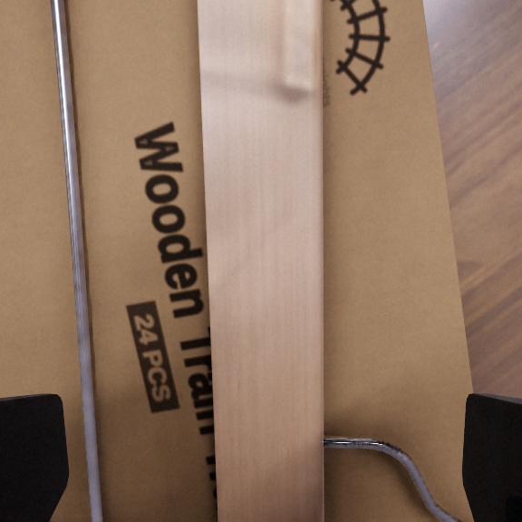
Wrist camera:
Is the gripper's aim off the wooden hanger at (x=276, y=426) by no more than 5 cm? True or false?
True.
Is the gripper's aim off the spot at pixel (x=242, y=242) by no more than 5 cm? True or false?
True.
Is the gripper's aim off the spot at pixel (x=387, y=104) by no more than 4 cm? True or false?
False.
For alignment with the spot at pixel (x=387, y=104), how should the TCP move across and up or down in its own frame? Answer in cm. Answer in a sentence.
In the gripper's own frame, pointing the fingers straight at the spot at pixel (x=387, y=104) calls for a shift of 3 cm right and 6 cm up.
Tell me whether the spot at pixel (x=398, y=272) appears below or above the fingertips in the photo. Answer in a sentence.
The spot at pixel (x=398, y=272) appears above the fingertips in the photo.
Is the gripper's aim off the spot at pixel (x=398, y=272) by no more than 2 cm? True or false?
False.
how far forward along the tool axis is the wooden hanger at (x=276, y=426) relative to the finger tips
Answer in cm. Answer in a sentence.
Measured along the approach axis, the fingertips are short of the wooden hanger at (x=276, y=426) by 5 cm.
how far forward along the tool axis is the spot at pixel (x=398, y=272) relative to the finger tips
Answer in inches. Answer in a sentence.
Looking down the gripper's axis, the fingertips are behind the spot at pixel (x=398, y=272) by 2 in.
